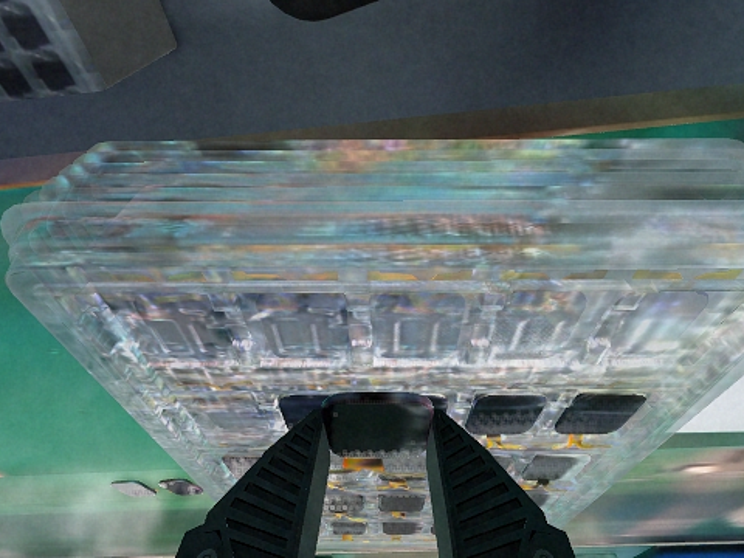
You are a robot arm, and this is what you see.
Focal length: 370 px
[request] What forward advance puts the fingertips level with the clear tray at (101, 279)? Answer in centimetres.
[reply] 0.9 centimeters
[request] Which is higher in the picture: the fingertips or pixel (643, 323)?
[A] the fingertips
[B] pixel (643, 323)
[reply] B
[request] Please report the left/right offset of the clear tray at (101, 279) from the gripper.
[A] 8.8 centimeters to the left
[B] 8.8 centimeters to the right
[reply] A
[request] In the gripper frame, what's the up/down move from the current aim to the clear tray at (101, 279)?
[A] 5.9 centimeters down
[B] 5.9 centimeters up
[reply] B
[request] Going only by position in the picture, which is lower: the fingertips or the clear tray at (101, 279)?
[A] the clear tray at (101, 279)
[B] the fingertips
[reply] B
